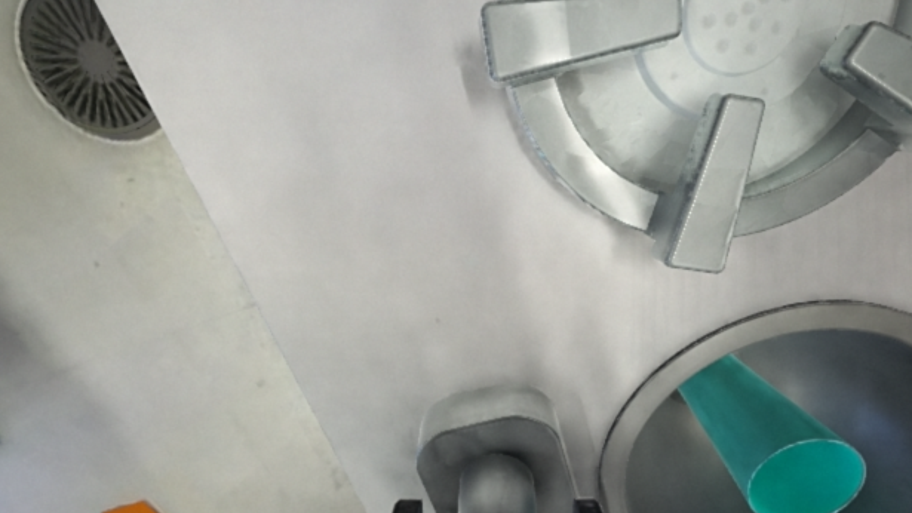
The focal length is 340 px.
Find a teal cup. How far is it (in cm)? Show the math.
Pixel: (814, 475)
Endpoints: (735, 482), (796, 403)
Span in pixels = sqrt((796 - 735)^2 + (482 - 403)^2) = 100 px
Actual span: about 4.6 cm
Distance from the camera = focal length * actual span / span in pixels = 340 * 4.6 / 100 = 15.6 cm
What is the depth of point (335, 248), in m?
0.123
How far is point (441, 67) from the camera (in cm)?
10.6
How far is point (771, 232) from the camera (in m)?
0.121
